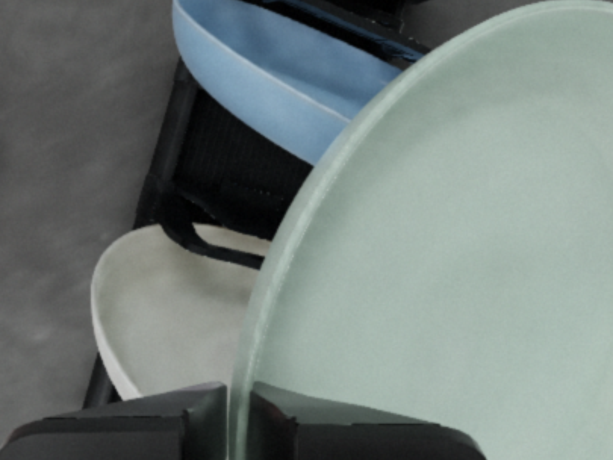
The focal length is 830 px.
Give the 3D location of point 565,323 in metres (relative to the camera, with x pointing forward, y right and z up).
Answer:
(0.276, 0.084, -0.030)

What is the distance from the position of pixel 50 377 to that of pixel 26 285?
5.4 centimetres

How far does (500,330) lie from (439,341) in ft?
0.08

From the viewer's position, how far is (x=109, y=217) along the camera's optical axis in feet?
1.43

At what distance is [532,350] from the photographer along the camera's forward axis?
0.881ft

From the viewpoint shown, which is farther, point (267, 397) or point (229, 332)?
point (229, 332)

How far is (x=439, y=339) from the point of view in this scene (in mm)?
242

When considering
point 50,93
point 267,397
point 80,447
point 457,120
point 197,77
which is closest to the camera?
point 80,447

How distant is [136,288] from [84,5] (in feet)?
0.47

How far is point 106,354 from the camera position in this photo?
31.6 cm

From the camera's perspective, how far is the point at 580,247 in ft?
0.89

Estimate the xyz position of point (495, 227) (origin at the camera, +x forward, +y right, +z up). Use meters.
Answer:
(0.245, 0.055, 0.001)

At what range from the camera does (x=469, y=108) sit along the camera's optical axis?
22.9 centimetres

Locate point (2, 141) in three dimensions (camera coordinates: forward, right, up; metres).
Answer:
(0.402, -0.151, 0.044)

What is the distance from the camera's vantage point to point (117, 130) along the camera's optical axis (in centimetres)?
42.8

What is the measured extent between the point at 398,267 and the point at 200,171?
236 mm

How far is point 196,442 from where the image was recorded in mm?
135

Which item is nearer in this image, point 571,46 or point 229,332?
point 571,46

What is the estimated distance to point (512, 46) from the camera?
0.22m

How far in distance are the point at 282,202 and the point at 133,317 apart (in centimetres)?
12.3

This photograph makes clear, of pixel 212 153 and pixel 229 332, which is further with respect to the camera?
pixel 212 153

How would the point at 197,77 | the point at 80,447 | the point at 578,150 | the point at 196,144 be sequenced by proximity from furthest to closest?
1. the point at 196,144
2. the point at 197,77
3. the point at 578,150
4. the point at 80,447

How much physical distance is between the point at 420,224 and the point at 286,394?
78 millimetres
